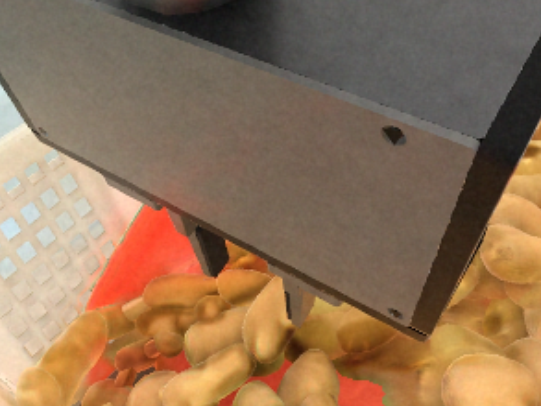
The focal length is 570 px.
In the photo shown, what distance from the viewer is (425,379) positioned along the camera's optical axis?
30.8 cm

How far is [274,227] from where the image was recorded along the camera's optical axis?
0.153 metres

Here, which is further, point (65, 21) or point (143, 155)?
point (143, 155)

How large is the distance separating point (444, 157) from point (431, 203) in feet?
0.045

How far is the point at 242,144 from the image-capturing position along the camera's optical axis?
128 mm

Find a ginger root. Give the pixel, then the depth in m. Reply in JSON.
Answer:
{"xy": [231, 336], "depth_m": 0.312}

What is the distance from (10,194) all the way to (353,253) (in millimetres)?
238

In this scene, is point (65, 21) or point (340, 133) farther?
point (65, 21)

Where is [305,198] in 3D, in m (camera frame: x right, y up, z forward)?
(0.008, 0.001, 0.132)

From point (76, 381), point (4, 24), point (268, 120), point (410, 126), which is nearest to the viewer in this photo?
point (410, 126)

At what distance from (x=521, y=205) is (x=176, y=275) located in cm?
19.6

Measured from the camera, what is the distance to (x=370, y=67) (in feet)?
0.335

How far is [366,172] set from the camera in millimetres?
111

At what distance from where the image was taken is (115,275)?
1.153 ft

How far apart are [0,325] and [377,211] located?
27.1 centimetres

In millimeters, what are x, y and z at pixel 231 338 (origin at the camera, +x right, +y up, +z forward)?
(-22, -74, 312)

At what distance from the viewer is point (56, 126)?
0.185 m

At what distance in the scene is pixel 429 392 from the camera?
302 millimetres
